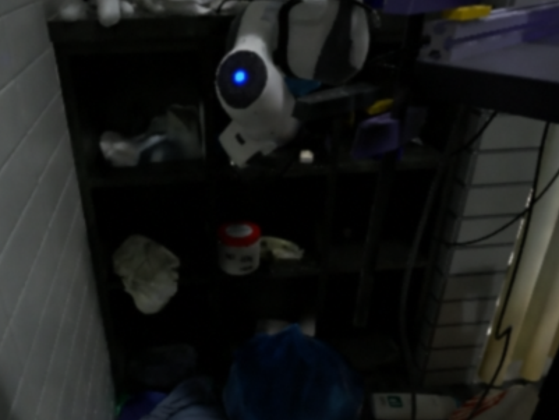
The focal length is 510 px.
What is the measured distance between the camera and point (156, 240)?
1.256 m

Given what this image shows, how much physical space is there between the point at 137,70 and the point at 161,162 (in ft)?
0.701

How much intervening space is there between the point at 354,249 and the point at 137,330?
25.79 inches

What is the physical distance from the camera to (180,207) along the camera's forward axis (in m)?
1.257

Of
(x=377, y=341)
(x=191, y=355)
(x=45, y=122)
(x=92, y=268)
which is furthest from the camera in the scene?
(x=377, y=341)

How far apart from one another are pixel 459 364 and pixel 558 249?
1.209 feet

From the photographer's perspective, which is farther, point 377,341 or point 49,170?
point 377,341

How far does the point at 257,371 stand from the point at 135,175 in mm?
506

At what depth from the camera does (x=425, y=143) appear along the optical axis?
119.6 cm

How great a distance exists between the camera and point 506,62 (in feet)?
1.271

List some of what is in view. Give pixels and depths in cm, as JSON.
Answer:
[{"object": "blue plastic bag", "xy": [304, 387], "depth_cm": 107.3}, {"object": "crumpled light cloth", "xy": [151, 276], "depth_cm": 109.8}]

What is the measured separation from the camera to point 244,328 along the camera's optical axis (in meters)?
1.446

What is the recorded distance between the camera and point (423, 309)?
1.287 meters

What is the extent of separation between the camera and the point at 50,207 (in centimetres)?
76.1

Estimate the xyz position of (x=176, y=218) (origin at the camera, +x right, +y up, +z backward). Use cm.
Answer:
(-26.4, -2.2, -126.9)

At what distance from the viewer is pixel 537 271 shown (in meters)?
1.206

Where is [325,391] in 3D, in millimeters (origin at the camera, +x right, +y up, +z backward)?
(94, -380, -1055)

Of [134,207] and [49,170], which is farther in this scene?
[134,207]
